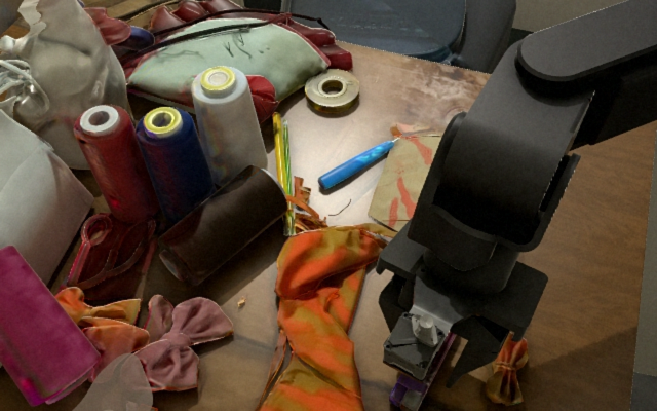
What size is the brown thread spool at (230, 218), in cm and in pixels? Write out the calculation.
Physical span ≈ 11.7 cm
Endpoints: (168, 269), (277, 180)
Span in the image = √((277 - 168)² + (269 - 180)²) = 141 px
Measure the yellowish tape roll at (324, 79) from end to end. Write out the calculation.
Physical span ≈ 5.8 cm
Endpoints: (305, 90), (360, 90)
Span in the image = 360 - 305 = 55 px
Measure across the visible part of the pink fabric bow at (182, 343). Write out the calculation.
Physical span ≈ 7.9 cm
Endpoints: (169, 391), (197, 296)
Span in the image = √((197 - 169)² + (391 - 296)²) = 99 px
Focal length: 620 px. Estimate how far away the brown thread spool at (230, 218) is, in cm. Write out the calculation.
Depth = focal length · physical span / span in the image = 620 · 11.7 / 141 = 51.4 cm
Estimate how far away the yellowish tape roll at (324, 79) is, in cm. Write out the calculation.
Depth = focal length · physical span / span in the image = 620 · 5.8 / 55 = 65.4 cm
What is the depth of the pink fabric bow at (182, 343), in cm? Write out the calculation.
Depth = focal length · physical span / span in the image = 620 · 7.9 / 99 = 49.5 cm
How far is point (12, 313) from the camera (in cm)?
42.6
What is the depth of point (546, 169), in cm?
33.6
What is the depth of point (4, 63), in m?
0.540
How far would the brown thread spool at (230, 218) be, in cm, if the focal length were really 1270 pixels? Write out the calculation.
Depth = focal length · physical span / span in the image = 1270 · 11.7 / 141 = 105.4 cm
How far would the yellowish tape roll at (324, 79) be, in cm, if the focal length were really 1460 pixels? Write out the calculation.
Depth = focal length · physical span / span in the image = 1460 · 5.8 / 55 = 154.0 cm
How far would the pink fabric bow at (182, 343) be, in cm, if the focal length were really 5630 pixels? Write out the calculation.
Depth = focal length · physical span / span in the image = 5630 · 7.9 / 99 = 449.3 cm
